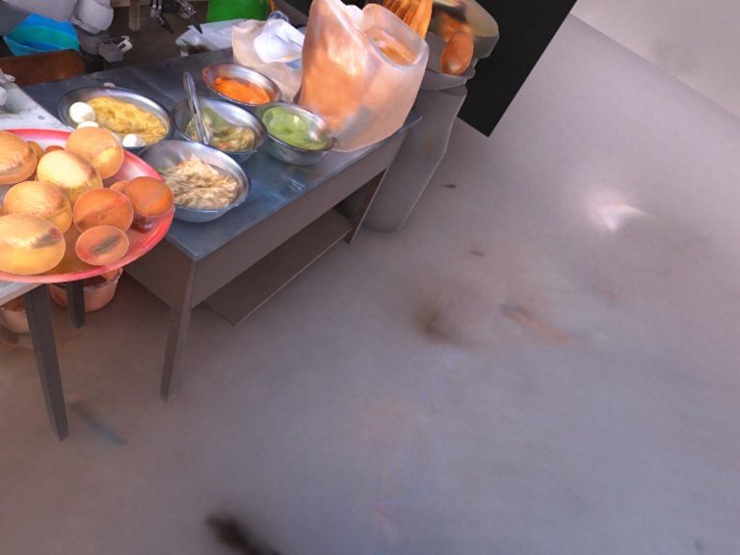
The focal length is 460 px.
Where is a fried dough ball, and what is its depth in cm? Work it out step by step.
Position in the image: (99, 238)
Edges: (102, 225), (102, 264)
Size in the image = 264 − 225 = 39 px
Actual size ≈ 6.2 cm
Depth = focal length × actual size / size in the image = 460 × 6.2 / 39 = 73.1 cm
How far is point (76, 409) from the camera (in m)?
1.32
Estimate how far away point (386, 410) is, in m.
1.72
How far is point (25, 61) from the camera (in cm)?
126.1
